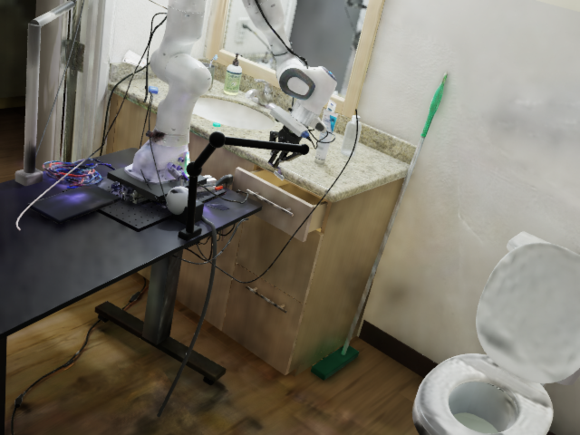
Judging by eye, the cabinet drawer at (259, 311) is 2.60m from the camera.
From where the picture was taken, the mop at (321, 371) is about 2.69m away.
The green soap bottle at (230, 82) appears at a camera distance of 2.96m.
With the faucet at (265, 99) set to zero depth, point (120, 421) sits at -0.64m.
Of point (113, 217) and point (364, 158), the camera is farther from point (364, 158).
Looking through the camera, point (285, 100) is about 2.95m away.
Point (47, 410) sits 2.25m from the camera.
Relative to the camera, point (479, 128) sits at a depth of 2.44m.
